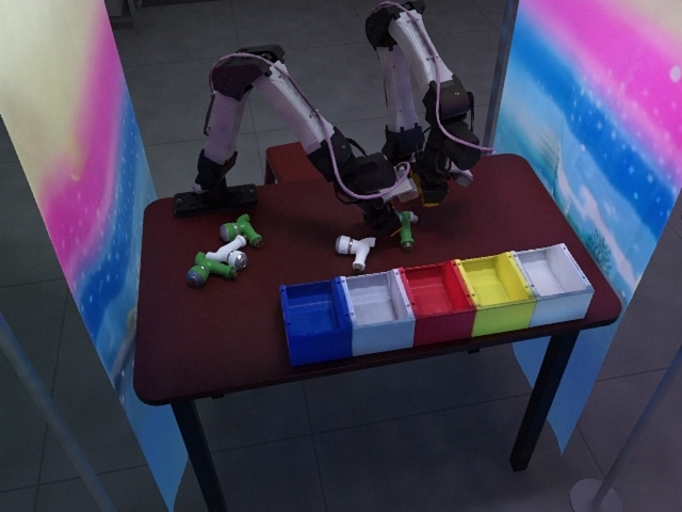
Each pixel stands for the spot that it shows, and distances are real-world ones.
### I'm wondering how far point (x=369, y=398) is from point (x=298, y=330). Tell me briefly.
Roughly 2.7 feet in a straight line.

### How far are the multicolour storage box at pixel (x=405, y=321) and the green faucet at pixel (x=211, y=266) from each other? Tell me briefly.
About 1.5 feet, straight-line.

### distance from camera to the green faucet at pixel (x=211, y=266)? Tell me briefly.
Depth: 4.5 feet.

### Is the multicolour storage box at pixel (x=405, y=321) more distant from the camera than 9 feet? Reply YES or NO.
NO

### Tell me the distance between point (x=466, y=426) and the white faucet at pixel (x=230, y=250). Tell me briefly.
Roughly 3.2 feet in a straight line.

